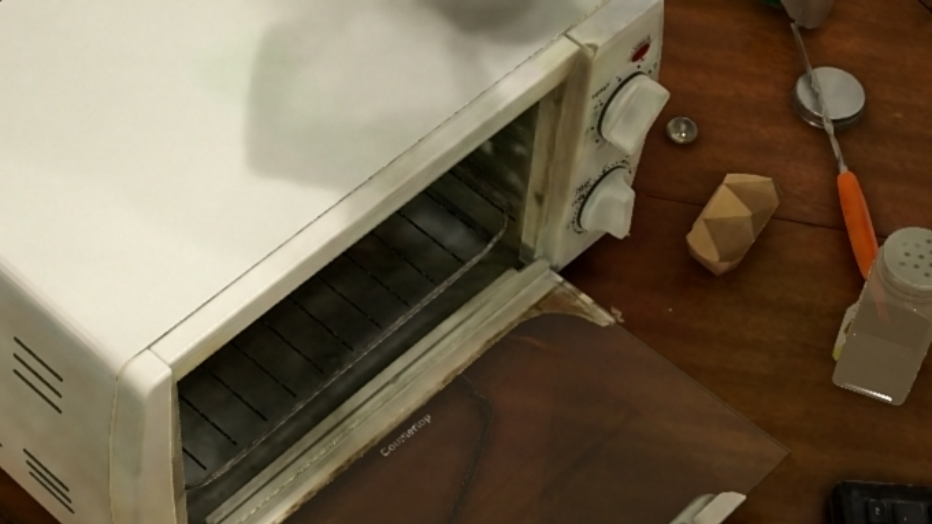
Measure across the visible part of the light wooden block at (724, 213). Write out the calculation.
True size: about 3.4 cm
Edges: (707, 202), (756, 235)
Size in the image = sqrt((756 - 707)^2 + (235 - 202)^2) = 59 px
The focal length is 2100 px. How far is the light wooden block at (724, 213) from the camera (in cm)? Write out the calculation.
Depth = focal length * true size / size in the image = 2100 * 3.4 / 59 = 121.0 cm
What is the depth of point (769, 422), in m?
1.15
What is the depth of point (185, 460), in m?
1.09
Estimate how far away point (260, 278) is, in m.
0.93
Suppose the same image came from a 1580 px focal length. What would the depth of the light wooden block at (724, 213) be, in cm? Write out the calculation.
Depth = focal length * true size / size in the image = 1580 * 3.4 / 59 = 91.1 cm
